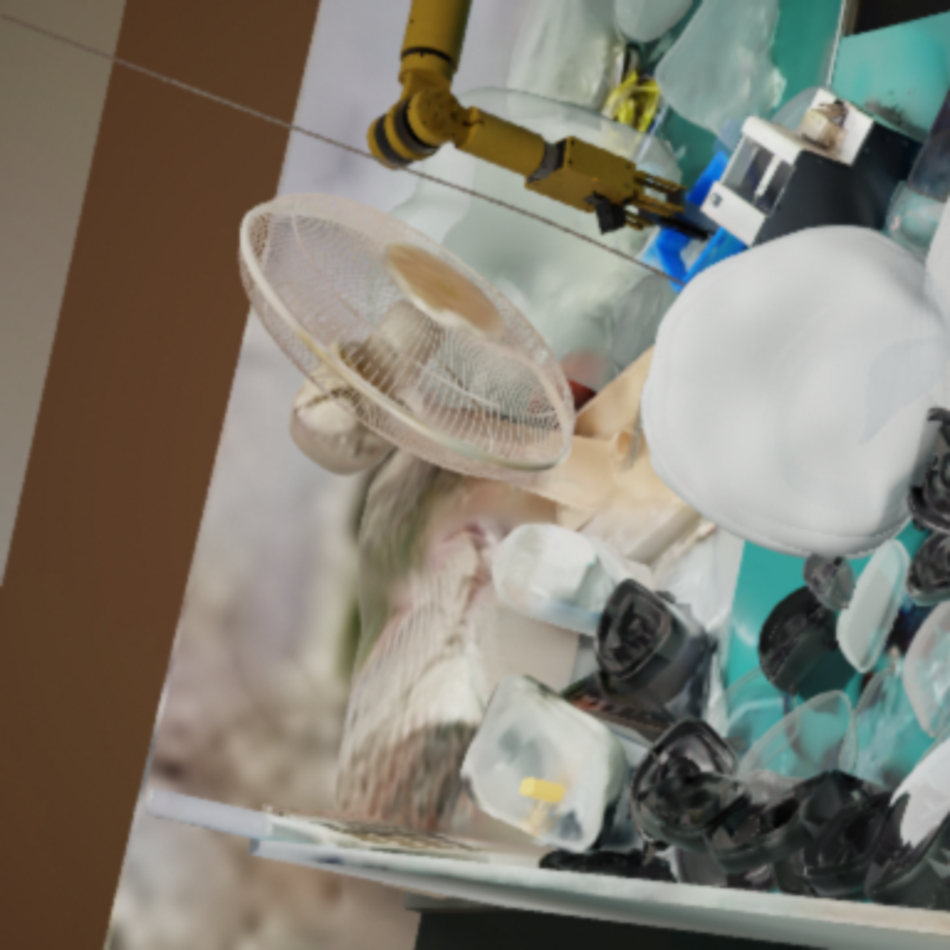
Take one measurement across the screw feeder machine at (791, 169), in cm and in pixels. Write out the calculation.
True span ≈ 18.1 cm
Endpoints: (737, 142), (885, 216)
Span in the image = √((885 - 737)² + (216 - 142)²) = 165 px
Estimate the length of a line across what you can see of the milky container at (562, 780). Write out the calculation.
True span ≈ 14.2 cm
Endpoints: (535, 835), (594, 717)
Span in the image = √((594 - 535)² + (835 - 717)²) = 132 px
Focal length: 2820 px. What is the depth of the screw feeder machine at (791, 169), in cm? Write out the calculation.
Depth = focal length · true span / span in the image = 2820 · 18.1 / 165 = 309.3 cm
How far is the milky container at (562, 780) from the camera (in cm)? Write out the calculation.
Depth = focal length · true span / span in the image = 2820 · 14.2 / 132 = 303.4 cm
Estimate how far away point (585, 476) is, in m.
3.219
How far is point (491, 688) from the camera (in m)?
3.230
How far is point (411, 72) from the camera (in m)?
3.100
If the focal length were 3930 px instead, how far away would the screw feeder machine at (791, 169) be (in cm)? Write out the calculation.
Depth = focal length · true span / span in the image = 3930 · 18.1 / 165 = 431.1 cm
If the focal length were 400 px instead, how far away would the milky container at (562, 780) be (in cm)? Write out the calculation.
Depth = focal length · true span / span in the image = 400 · 14.2 / 132 = 43.0 cm
